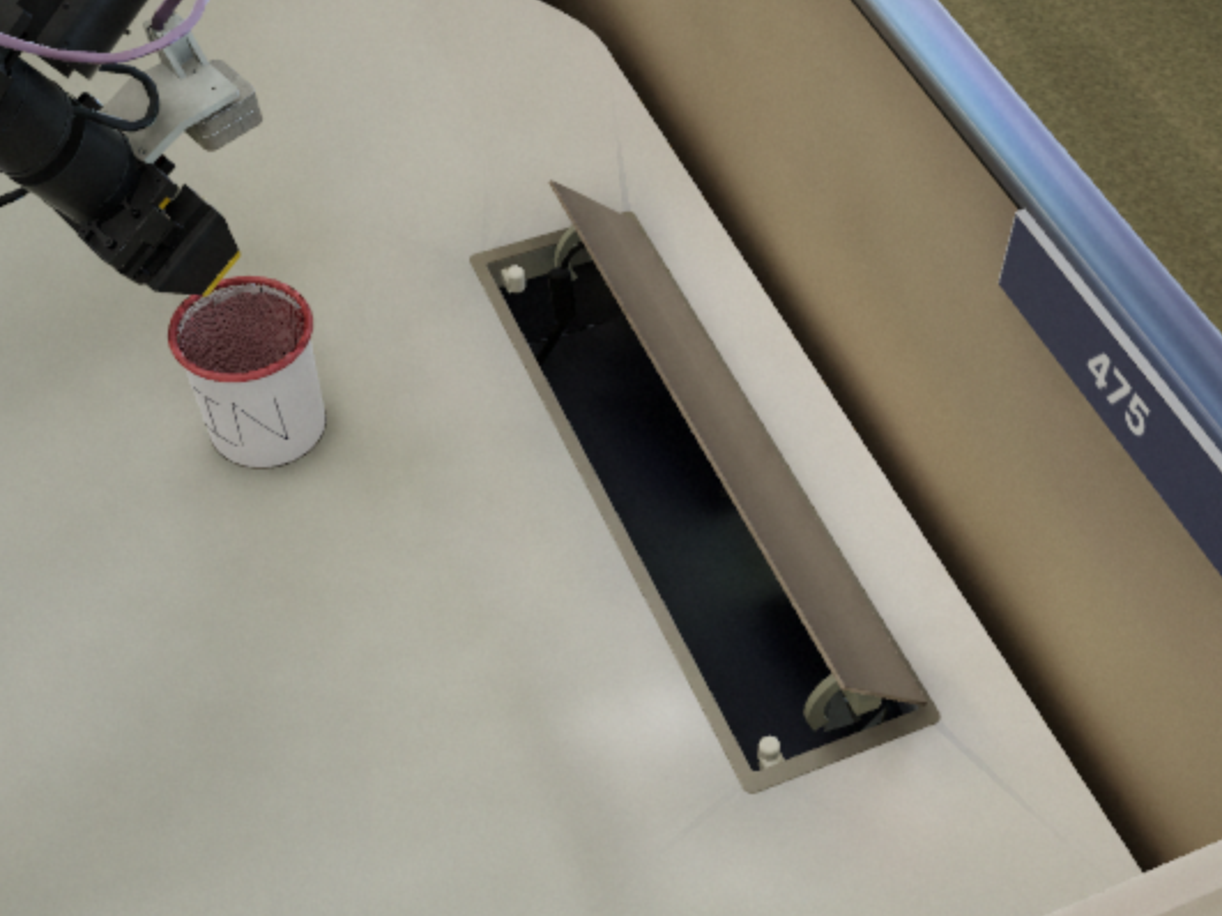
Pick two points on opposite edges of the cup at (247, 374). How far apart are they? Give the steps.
Actual size ≈ 8.4 cm
Opposite edges: (195, 398), (312, 346)
Size in pixels = sqrt((312 - 195)^2 + (398 - 346)^2) = 128 px
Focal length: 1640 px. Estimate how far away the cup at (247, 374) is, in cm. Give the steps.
Distance from the camera = focal length * actual size / size in pixels = 1640 * 8.4 / 128 = 107.6 cm
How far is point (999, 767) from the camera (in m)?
0.998
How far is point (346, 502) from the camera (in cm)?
109.9
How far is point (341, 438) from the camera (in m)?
1.130
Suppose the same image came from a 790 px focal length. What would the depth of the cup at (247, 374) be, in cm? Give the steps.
Distance from the camera = focal length * actual size / size in pixels = 790 * 8.4 / 128 = 51.8 cm
